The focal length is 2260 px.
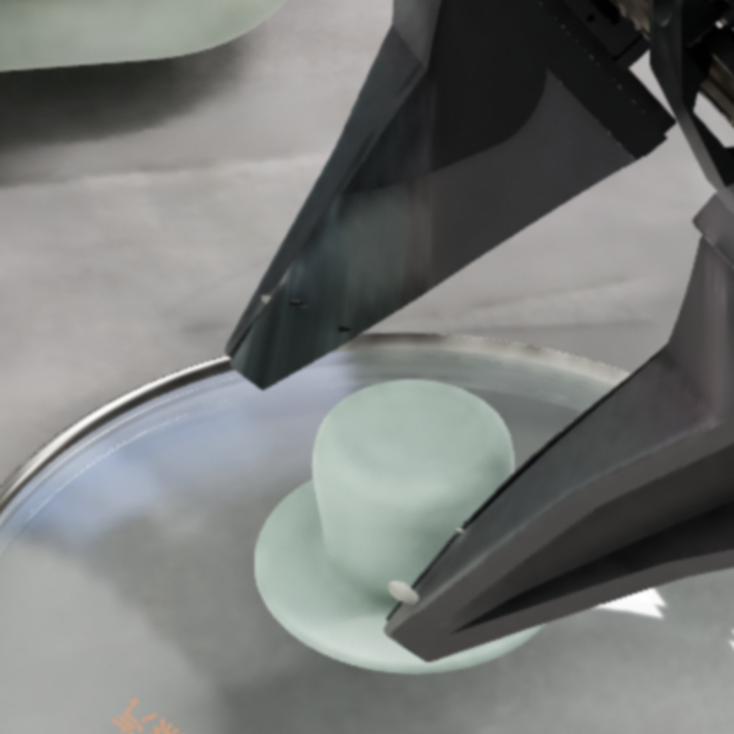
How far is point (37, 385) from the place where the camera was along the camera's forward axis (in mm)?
432

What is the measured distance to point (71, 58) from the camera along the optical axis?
492mm

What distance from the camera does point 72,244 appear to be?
469 mm

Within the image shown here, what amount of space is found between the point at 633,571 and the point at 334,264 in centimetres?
7.9

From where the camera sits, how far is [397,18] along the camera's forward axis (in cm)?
36.3

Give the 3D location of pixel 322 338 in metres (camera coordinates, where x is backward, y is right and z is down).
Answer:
(-0.369, -0.007, -0.005)

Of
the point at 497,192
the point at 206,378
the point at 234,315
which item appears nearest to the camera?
the point at 497,192

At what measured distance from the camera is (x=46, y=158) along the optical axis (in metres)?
0.50

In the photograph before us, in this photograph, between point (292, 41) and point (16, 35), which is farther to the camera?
point (292, 41)

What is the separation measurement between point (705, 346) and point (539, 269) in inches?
6.95

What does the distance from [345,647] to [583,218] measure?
0.534 ft

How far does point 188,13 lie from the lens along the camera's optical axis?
0.48 m

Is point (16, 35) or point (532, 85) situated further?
point (16, 35)

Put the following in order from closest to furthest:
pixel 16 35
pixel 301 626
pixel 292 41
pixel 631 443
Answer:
pixel 631 443 < pixel 301 626 < pixel 16 35 < pixel 292 41

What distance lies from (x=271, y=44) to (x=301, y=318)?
0.18 metres

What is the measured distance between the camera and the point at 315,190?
0.36 metres

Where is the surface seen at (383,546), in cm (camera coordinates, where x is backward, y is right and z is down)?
(-33.8, 0.3, 2.7)

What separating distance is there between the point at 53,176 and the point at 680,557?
8.63 inches

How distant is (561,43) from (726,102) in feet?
0.14

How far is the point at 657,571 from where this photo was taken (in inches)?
12.41

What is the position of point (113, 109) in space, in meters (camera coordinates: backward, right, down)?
(-0.512, -0.057, -0.058)

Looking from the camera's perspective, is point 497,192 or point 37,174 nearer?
point 497,192

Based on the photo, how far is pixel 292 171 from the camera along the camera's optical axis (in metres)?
0.49
